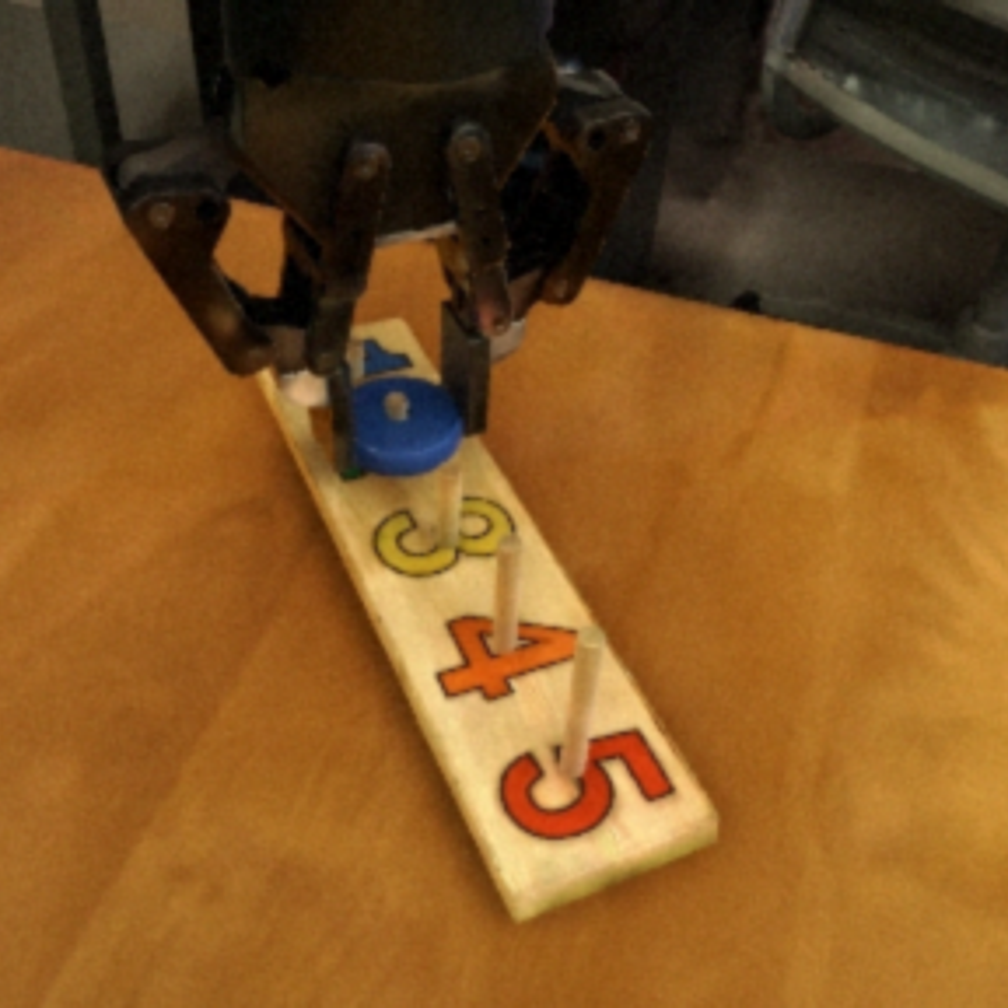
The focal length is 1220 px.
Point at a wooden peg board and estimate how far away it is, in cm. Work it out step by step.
Position in the image: (446, 621)
Edges: (388, 657), (563, 569)
Size in the image = sqrt((563 - 388)^2 + (657 - 569)^2) = 196 px
True size: about 5.6 cm
Distance = focal length * true size / size in the image = 1220 * 5.6 / 196 = 34.9 cm
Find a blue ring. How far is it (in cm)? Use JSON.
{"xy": [421, 435], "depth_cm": 35.5}
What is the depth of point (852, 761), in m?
0.32
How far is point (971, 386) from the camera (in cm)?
44.1
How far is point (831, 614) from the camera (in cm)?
35.6
